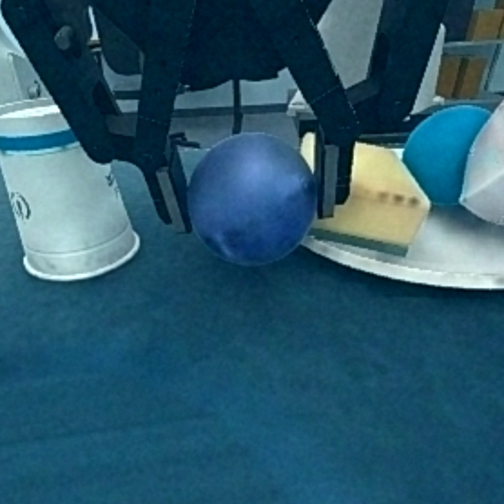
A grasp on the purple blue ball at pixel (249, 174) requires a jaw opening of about 6 cm.
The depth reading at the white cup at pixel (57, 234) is 22 cm.
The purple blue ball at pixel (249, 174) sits 16 cm from the camera.
